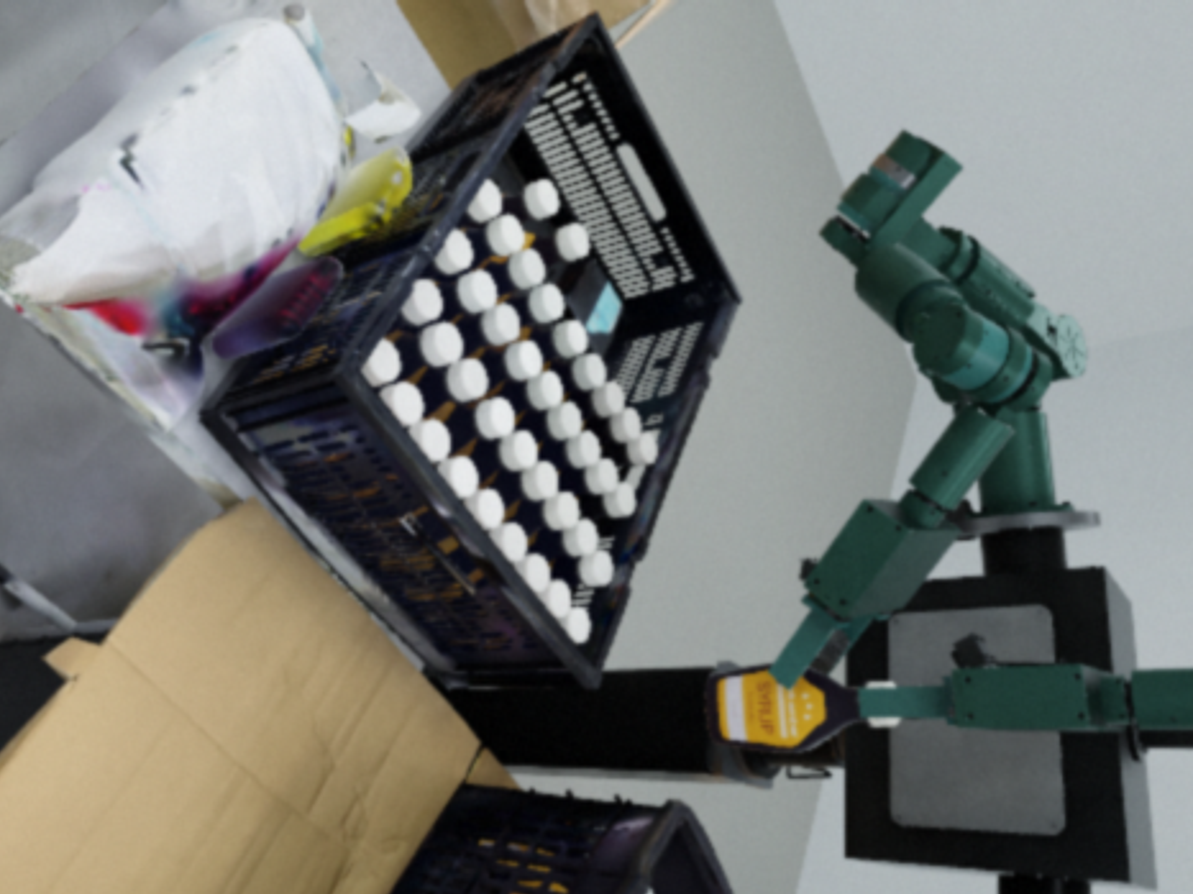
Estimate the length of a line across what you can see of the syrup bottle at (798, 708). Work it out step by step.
Real size ≈ 13.9 cm
Edges: (706, 708), (859, 708)
Apparent size = 859 − 706 = 153 px
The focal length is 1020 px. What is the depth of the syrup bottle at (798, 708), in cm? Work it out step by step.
Distance from the camera = focal length × real size / apparent size = 1020 × 13.9 / 153 = 92.7 cm
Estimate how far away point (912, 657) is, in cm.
117.4
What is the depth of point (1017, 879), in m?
1.08
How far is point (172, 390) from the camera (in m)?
0.87
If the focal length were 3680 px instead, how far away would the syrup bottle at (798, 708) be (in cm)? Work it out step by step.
Distance from the camera = focal length × real size / apparent size = 3680 × 13.9 / 153 = 334.3 cm
